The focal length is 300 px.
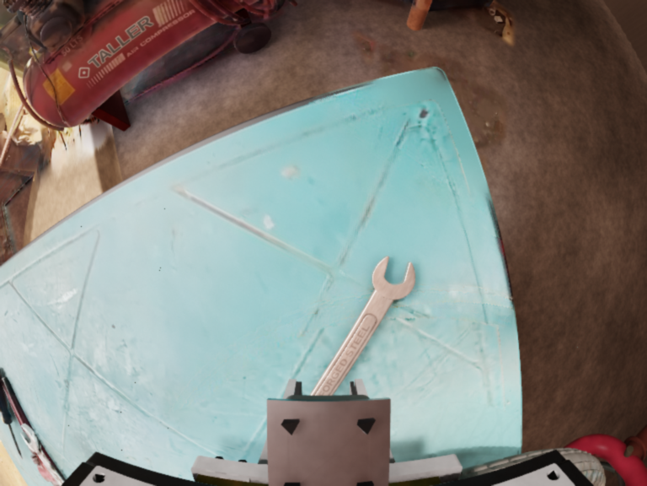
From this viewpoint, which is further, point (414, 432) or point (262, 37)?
point (262, 37)

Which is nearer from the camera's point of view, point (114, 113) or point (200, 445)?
point (200, 445)

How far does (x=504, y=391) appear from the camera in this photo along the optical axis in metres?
0.200

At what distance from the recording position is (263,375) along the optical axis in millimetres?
204

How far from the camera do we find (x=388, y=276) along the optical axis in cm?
20.1

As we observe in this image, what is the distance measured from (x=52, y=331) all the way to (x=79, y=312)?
5.7 centimetres

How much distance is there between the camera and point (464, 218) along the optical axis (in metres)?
0.199

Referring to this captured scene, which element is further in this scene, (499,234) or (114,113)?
(114,113)

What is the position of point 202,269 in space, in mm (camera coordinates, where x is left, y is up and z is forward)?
(86, -19, 204)

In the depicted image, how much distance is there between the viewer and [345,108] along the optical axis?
0.200 metres

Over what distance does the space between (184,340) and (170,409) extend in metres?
0.071

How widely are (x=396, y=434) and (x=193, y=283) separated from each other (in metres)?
0.196

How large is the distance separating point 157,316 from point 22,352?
0.234 meters

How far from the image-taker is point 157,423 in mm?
207

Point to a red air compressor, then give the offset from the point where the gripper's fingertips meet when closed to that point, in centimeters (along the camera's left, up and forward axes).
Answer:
[108,53], offset (60.4, 61.1, 42.4)

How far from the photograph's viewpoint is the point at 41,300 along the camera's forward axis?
20.8 cm

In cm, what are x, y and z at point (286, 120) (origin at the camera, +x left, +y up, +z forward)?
(2.6, 8.7, 20.1)

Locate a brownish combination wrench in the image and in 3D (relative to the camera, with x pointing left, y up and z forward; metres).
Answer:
(339, 366), at (-0.011, -0.084, 0.195)

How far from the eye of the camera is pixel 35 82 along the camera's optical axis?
509mm
